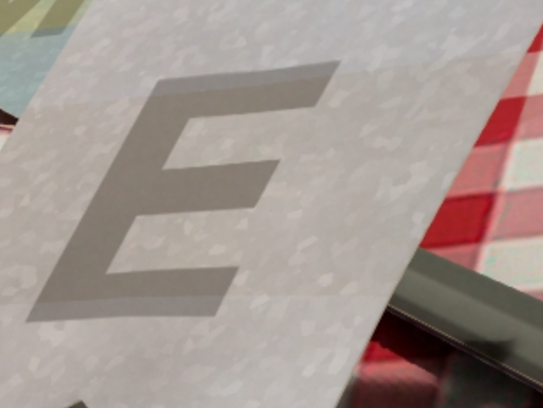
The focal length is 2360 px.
Q: Distance of the surface at (482, 345) relative to the pale grey pennant at (185, 101) in centimetres?
A: Around 8 cm.
Q: Judging from the image, how far is the surface at (306, 240) from the surface at (109, 166) in centimetres?
A: Around 6 cm.
Q: please estimate depth for the pale grey pennant at (185, 101)
[centimetres]
A: Around 47 cm.
Q: What distance separates the surface at (306, 240) from the camera in centimetres?
A: Around 42 cm.
Q: Tell me the distance between the camera and the surface at (57, 333). [centimetres]
A: Around 43 cm.
